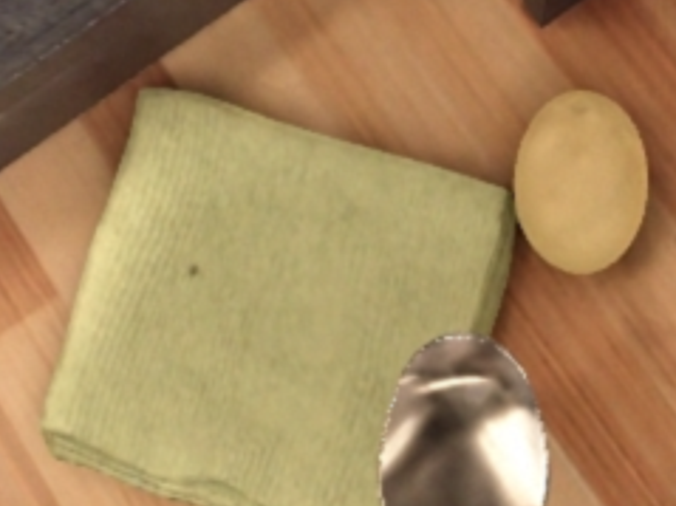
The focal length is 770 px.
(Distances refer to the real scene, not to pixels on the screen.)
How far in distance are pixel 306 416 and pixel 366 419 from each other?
0.051 ft

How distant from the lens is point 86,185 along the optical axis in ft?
0.768

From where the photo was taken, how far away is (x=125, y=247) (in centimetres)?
21.9

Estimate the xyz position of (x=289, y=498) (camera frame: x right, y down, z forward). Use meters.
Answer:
(-0.011, 0.063, 0.200)

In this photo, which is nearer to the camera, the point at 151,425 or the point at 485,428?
the point at 485,428

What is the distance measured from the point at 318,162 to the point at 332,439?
74 millimetres

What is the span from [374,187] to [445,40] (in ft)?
0.162

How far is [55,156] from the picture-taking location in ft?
0.779

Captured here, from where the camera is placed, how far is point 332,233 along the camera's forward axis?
0.208 m

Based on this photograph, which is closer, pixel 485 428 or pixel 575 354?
pixel 485 428

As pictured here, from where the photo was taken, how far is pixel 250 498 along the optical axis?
0.662 ft

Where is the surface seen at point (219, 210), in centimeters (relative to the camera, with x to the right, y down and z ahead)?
(-3.1, -1.1, 21.5)

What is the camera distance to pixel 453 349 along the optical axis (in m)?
0.142

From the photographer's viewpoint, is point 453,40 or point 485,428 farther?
point 453,40

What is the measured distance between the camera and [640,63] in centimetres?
20.7

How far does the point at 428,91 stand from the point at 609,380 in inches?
3.71

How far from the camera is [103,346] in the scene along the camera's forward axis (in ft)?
0.708

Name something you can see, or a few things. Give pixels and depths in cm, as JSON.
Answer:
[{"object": "yellow potato", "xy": [581, 213], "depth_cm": 17.6}, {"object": "green cloth", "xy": [193, 306], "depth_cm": 21.3}]
